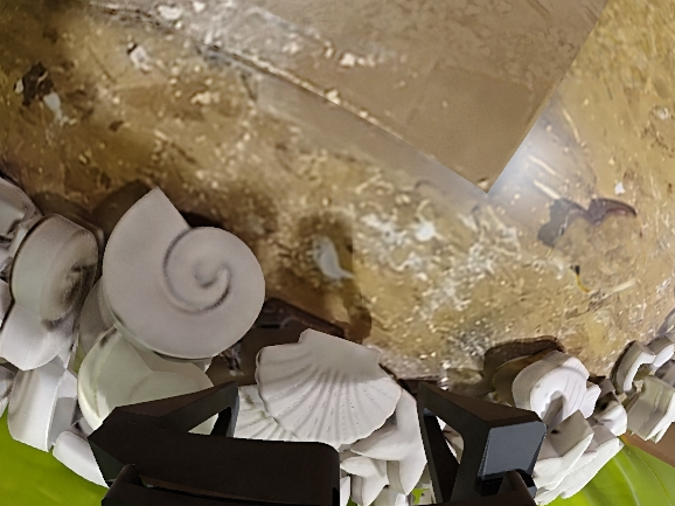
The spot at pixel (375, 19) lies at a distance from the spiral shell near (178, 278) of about 0.129 meters.
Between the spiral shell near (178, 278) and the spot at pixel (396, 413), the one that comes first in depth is the spiral shell near (178, 278).
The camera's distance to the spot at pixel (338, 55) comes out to 0.127 meters.
